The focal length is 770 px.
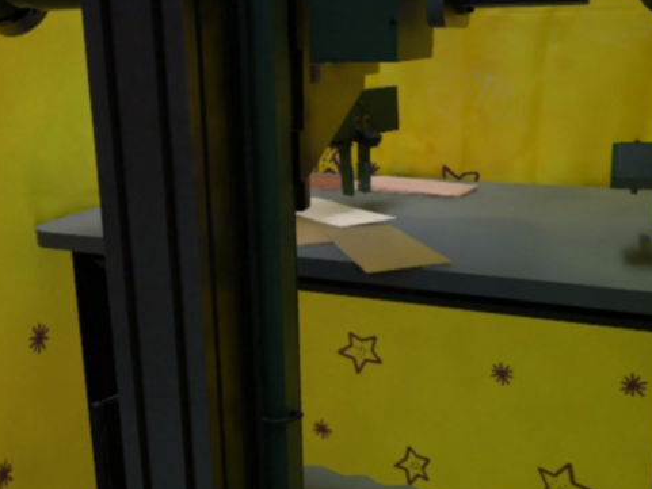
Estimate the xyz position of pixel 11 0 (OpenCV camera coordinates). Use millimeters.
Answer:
(-351, -273, 860)

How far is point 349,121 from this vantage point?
117.5cm

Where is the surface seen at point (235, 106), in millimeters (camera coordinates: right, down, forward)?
(-70, -106, 593)

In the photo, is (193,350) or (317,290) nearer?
(193,350)

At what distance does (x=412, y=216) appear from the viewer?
1.183 metres

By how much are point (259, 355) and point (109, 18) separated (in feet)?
0.941

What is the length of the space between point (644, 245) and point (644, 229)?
92 millimetres

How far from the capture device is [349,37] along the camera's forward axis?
0.687m

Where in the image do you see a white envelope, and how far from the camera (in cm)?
(342,214), 119.0 cm

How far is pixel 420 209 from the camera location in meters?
1.229

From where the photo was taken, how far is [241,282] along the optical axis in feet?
2.054

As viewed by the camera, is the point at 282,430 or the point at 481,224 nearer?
the point at 282,430

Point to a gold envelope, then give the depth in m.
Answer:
[391,251], 0.975 m

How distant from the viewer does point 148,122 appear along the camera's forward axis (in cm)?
53.9

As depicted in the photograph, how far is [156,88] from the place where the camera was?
0.530m

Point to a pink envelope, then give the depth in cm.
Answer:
[441,187], 136.6 cm

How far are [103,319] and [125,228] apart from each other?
646 mm

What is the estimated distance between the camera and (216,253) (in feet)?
1.899

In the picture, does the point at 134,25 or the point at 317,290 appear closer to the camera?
the point at 134,25

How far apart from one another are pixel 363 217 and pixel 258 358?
0.560 meters
